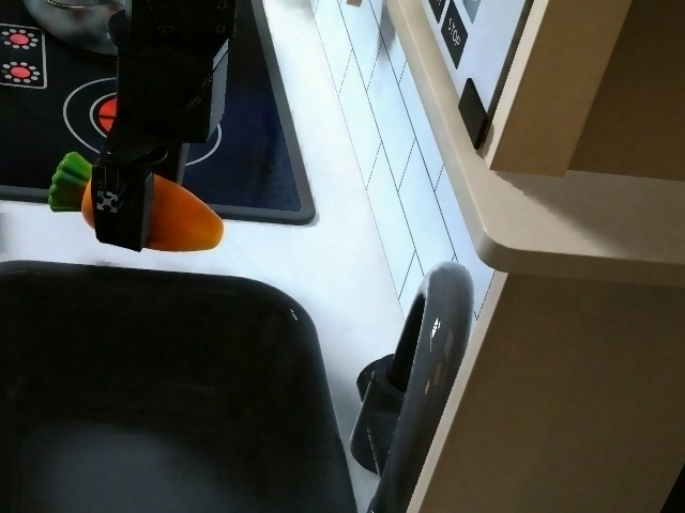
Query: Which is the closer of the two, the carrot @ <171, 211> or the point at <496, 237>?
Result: the point at <496, 237>
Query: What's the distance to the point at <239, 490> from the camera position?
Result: roughly 81.0 centimeters
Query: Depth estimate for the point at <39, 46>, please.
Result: roughly 97.0 centimeters
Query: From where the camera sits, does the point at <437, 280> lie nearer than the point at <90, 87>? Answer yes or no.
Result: yes
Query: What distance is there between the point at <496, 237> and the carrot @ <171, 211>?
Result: roughly 35.4 centimeters
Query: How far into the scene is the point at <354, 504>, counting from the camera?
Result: roughly 73.0 centimeters
